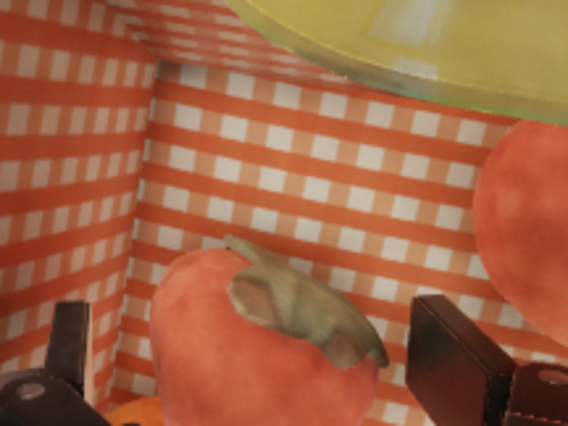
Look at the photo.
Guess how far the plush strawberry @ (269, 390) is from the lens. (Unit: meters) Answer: roughly 0.150 m
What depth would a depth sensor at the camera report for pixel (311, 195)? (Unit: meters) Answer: roughly 0.198 m
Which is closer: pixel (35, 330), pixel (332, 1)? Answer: pixel (332, 1)
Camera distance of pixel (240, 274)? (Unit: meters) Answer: roughly 0.169 m
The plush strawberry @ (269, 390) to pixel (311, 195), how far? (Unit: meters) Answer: roughly 0.062 m
